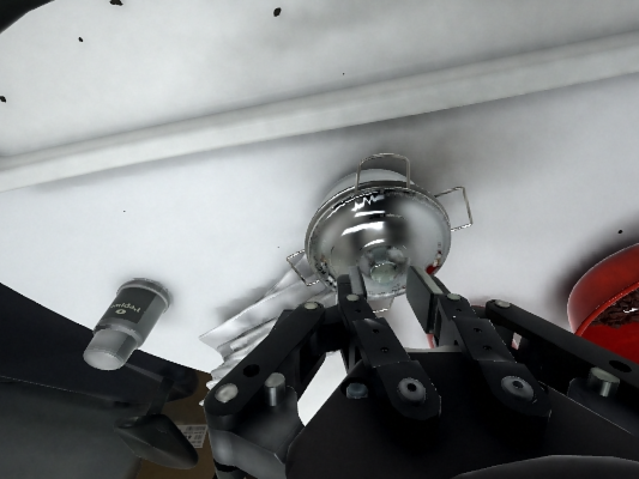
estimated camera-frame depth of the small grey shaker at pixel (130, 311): 247 mm
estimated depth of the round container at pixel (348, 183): 193 mm
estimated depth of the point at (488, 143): 189 mm
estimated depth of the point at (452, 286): 273 mm
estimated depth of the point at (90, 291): 284 mm
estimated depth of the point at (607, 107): 173 mm
